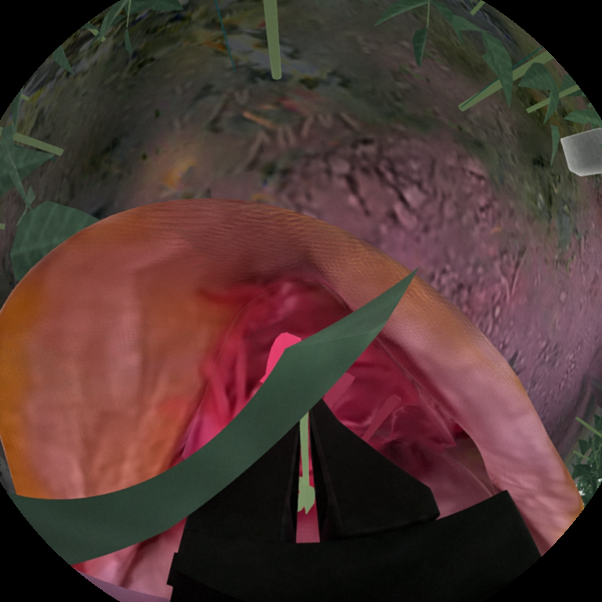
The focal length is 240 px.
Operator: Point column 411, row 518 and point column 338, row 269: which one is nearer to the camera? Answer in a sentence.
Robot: The nearer one is point column 411, row 518.
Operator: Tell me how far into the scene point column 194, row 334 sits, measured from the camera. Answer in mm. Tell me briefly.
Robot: Maybe 133 mm.
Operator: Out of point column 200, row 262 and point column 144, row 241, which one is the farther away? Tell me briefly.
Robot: Farther: point column 200, row 262
